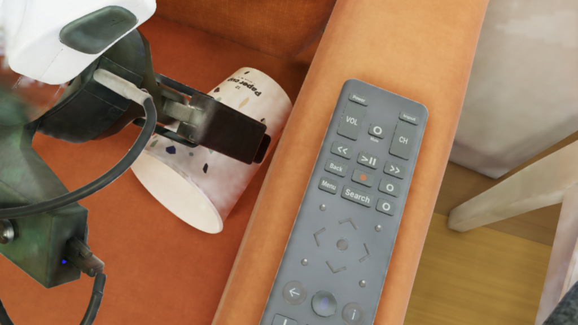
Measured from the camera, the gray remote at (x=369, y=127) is 294 millimeters away.
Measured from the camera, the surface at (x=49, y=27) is 267 millimeters away.
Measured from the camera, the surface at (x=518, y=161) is 939 millimeters away.
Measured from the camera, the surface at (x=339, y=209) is 277 millimeters away.
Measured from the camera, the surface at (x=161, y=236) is 483 millimeters away.
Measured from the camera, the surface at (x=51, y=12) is 269 millimeters away.
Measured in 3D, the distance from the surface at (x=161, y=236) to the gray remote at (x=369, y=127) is 245 millimeters.
